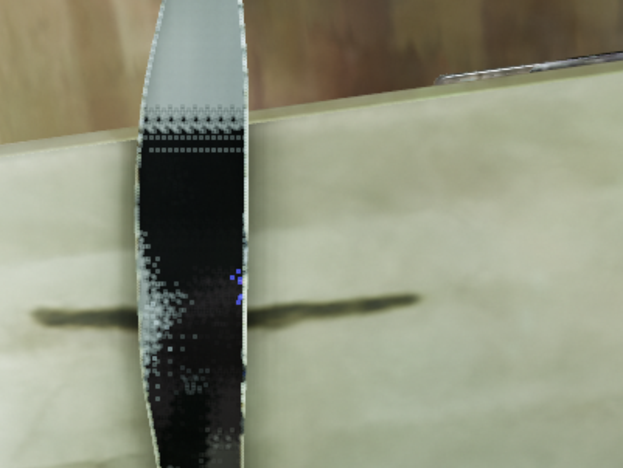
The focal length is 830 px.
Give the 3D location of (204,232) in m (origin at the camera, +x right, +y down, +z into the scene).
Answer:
(-0.022, 0.000, 0.161)

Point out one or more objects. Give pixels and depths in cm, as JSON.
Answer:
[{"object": "knife", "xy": [185, 333], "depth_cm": 16.4}]

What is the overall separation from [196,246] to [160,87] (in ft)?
0.103

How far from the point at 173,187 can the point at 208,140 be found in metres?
0.011

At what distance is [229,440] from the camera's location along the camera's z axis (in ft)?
0.551

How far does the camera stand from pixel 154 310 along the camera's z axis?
0.163 metres

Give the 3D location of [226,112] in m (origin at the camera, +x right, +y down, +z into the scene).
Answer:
(-0.017, -0.023, 0.158)

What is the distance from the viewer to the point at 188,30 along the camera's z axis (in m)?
0.156

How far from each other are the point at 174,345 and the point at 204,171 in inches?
1.40

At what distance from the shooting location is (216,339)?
0.165 m

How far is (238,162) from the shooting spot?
16.0 cm

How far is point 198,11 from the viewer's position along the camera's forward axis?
0.510 feet

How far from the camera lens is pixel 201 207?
0.161 m

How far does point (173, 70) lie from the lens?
15.7 cm
